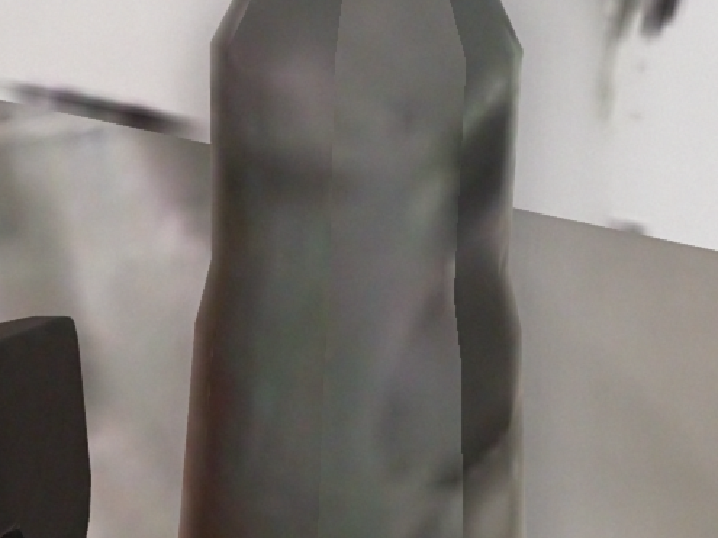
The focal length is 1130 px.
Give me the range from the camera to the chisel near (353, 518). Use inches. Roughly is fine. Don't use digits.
Four inches

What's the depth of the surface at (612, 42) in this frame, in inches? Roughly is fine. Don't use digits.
Four inches

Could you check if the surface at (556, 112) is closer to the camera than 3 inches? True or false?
False

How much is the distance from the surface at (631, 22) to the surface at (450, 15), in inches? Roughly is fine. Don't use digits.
One inch

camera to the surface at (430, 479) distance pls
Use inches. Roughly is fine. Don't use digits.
Four inches

